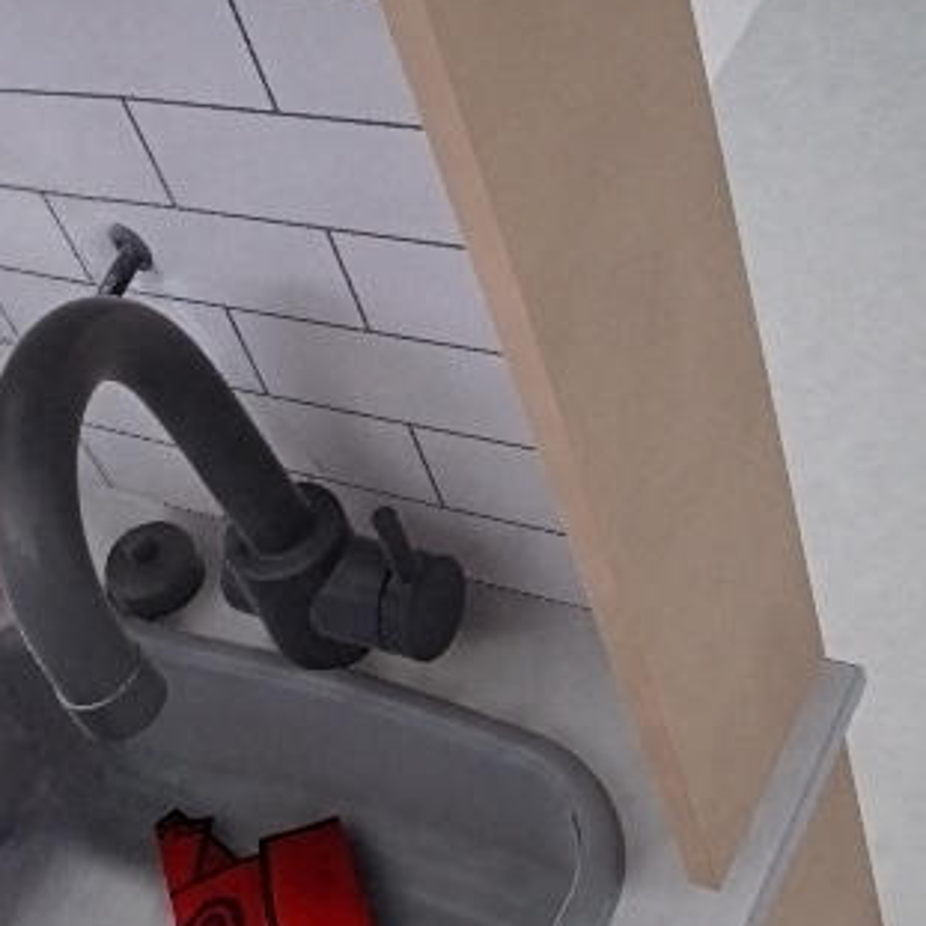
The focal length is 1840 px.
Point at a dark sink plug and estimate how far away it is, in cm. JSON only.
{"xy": [168, 576], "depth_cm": 59.7}
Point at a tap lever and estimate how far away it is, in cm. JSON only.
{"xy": [415, 626], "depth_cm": 52.6}
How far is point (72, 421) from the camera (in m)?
0.43
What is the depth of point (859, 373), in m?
1.50
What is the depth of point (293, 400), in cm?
54.5
